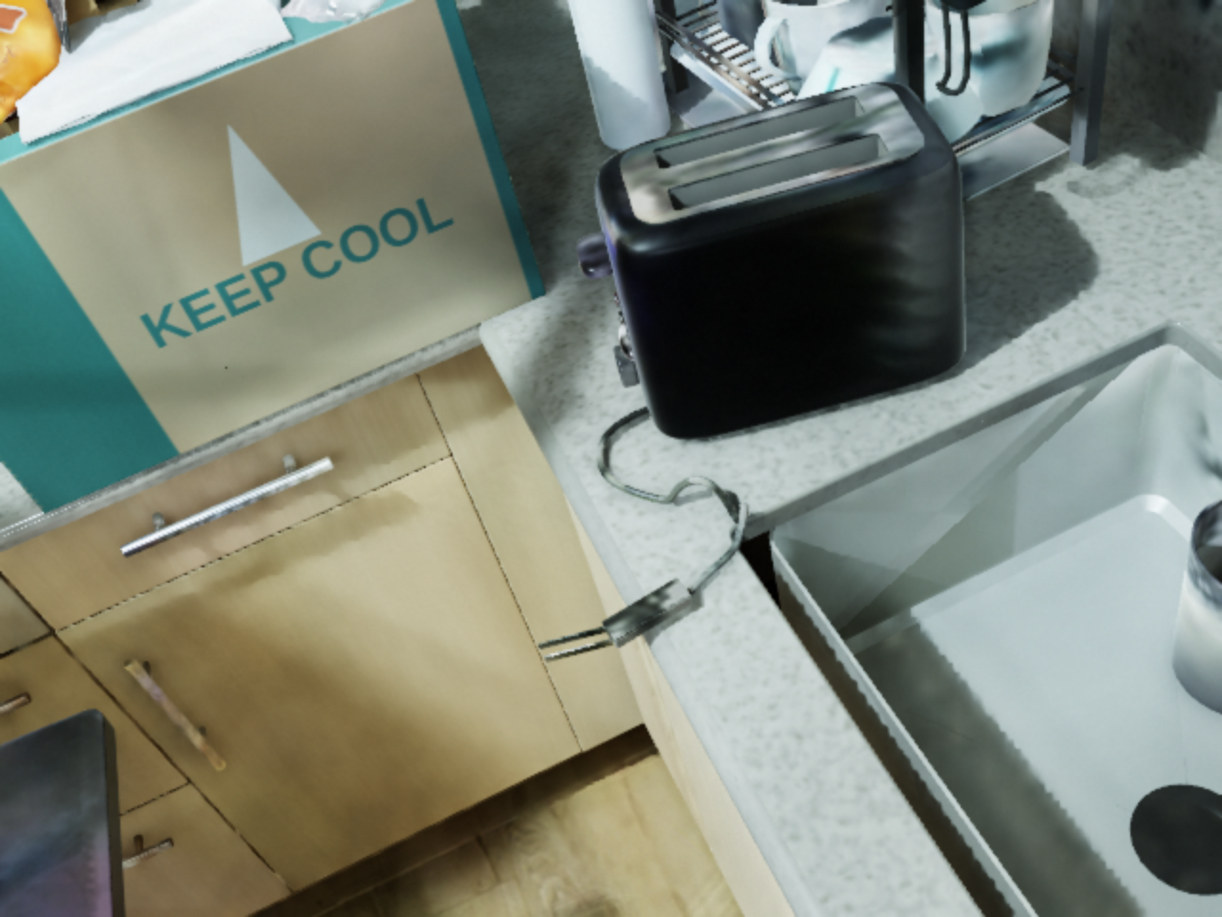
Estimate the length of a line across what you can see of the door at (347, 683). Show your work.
Physical size: about 41.3 cm
Opposite edges: (174, 761), (519, 607)
Size in pixels = sqrt((519 - 174)^2 + (761 - 607)^2) = 378 px
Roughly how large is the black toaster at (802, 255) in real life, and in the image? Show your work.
Physical size: about 24.3 cm
Opposite edges: (617, 305), (962, 213)
Size in pixels = sqrt((962 - 617)^2 + (305 - 213)^2) = 357 px
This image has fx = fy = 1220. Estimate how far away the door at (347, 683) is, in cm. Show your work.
Distance = focal length * physical size / size in pixels = 1220 * 41.3 / 378 = 133.3 cm
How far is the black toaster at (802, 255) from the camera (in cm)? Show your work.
Distance = focal length * physical size / size in pixels = 1220 * 24.3 / 357 = 83.0 cm
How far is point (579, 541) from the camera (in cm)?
137.1
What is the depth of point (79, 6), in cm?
102.7
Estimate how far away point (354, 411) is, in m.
1.138
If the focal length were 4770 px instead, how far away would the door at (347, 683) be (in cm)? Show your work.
Distance = focal length * physical size / size in pixels = 4770 * 41.3 / 378 = 521.2 cm
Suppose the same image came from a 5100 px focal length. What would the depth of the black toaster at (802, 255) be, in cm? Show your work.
Distance = focal length * physical size / size in pixels = 5100 * 24.3 / 357 = 347.1 cm
